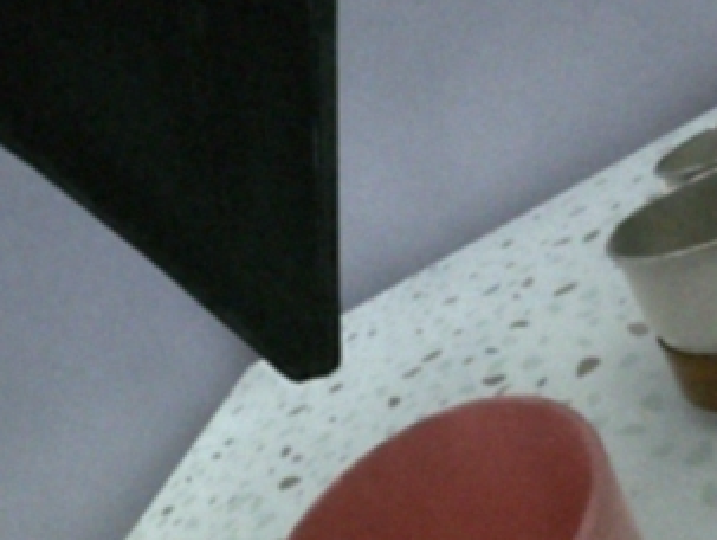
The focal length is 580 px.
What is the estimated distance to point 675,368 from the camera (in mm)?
235

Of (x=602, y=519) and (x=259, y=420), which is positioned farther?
(x=259, y=420)

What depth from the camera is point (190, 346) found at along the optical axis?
78.3 cm

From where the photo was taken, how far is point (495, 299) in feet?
1.694

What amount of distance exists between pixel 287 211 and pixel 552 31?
2.283ft

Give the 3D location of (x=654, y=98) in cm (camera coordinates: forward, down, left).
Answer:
(72.2, -19.4, -35.5)

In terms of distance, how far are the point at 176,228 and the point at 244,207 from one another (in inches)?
0.55

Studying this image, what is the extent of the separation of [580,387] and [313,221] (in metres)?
0.245

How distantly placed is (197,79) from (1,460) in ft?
1.647

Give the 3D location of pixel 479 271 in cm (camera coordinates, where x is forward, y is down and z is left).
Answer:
(62.2, 0.7, -13.1)

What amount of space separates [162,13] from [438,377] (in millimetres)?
357

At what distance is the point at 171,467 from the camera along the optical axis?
24.88 inches

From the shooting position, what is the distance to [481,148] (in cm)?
77.1

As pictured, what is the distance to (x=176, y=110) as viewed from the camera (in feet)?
0.385

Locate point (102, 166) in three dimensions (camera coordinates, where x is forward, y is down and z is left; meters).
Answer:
(0.118, -0.017, 0.047)

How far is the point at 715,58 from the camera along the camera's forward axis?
70.1cm

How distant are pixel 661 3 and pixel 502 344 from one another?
49.7 cm

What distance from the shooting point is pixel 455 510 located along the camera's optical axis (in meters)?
0.149

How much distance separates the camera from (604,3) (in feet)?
2.321
